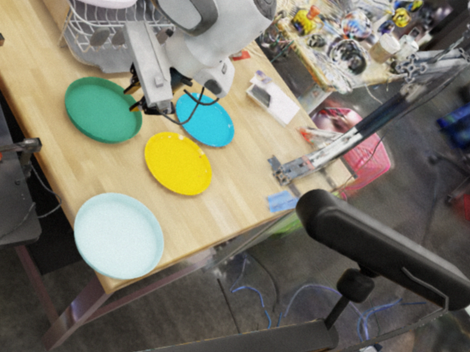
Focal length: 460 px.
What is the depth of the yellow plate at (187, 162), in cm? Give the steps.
Actual size ≈ 17.8 cm
Edge pixels: (151, 136), (204, 190)
Size in pixels = √((204 − 151)² + (190 − 136)²) = 76 px
Depth = focal length × actual size ÷ size in pixels = 460 × 17.8 ÷ 76 = 107.7 cm
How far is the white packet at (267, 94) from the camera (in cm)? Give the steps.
Actual size ≈ 17.4 cm
Edge pixels: (249, 80), (294, 116)
Size in pixels = √((294 − 249)² + (116 − 80)²) = 58 px
Depth = focal length × actual size ÷ size in pixels = 460 × 17.4 ÷ 58 = 138.0 cm
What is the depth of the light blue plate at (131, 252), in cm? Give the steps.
Actual size ≈ 18.5 cm
Edge pixels: (84, 203), (151, 270)
Size in pixels = √((151 − 84)² + (270 − 203)²) = 95 px
Depth = focal length × actual size ÷ size in pixels = 460 × 18.5 ÷ 95 = 89.6 cm
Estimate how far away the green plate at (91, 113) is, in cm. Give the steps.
Actual size ≈ 18.4 cm
Edge pixels: (68, 87), (136, 133)
Size in pixels = √((136 − 68)² + (133 − 87)²) = 82 px
Depth = focal length × actual size ÷ size in pixels = 460 × 18.4 ÷ 82 = 103.2 cm
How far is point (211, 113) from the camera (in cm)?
123.6
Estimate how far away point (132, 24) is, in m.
0.705
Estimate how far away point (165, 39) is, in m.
1.136
